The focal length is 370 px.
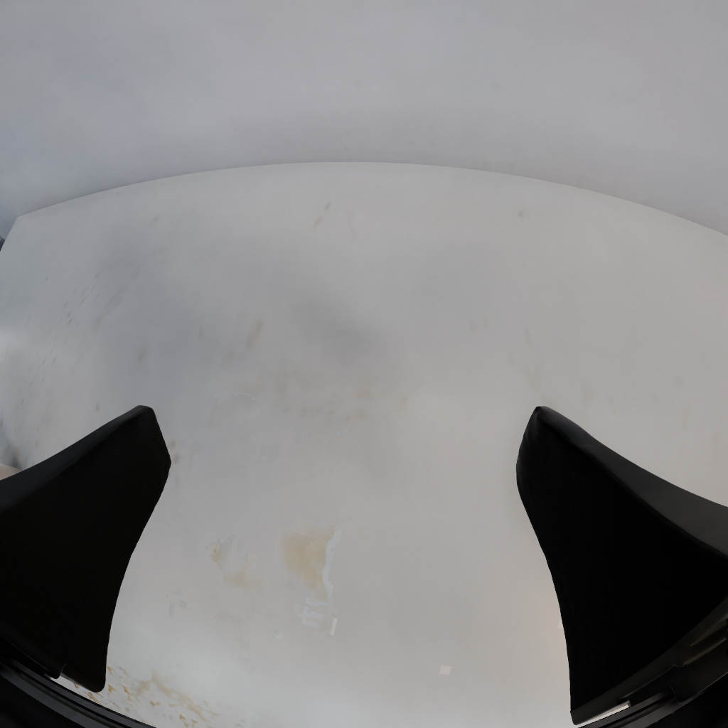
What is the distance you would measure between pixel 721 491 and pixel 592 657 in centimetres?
16.5

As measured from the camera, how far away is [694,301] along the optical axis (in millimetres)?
151

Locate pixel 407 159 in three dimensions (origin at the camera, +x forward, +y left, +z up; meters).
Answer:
(0.202, -0.027, 0.127)

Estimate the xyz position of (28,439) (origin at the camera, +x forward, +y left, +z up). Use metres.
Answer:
(0.196, 0.260, -0.059)

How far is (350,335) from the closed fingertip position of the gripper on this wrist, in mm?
91

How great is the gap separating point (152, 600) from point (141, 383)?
126mm

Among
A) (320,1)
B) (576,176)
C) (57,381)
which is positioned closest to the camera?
(320,1)

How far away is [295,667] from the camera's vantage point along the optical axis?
0.432 feet

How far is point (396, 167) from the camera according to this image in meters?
0.206

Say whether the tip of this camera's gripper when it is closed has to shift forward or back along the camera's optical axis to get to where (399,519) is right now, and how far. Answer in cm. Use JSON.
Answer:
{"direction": "forward", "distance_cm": 5.6}

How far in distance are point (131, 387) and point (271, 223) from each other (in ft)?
0.430

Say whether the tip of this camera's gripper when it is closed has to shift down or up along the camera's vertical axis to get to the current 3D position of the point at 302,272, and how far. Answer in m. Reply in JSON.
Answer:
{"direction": "up", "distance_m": 0.068}

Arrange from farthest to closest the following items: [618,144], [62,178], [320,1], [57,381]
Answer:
[62,178]
[57,381]
[618,144]
[320,1]

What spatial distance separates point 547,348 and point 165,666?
270 mm

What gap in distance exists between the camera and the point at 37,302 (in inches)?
9.34

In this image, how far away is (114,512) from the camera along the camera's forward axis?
2.63 inches

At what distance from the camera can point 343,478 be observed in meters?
0.157

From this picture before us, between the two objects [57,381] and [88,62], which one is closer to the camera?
[88,62]

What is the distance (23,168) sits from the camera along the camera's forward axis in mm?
218

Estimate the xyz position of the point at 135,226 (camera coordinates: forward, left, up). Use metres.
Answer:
(0.233, 0.178, 0.107)

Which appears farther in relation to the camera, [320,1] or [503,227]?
[503,227]

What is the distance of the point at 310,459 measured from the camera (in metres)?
0.162

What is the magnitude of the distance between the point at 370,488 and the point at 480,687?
114mm

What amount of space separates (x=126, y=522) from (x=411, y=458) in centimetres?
11.5

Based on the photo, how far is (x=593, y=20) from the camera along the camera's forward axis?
8.3 cm

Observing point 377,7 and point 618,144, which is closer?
point 377,7

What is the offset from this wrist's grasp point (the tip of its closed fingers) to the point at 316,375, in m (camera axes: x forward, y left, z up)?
(0.082, 0.015, 0.014)
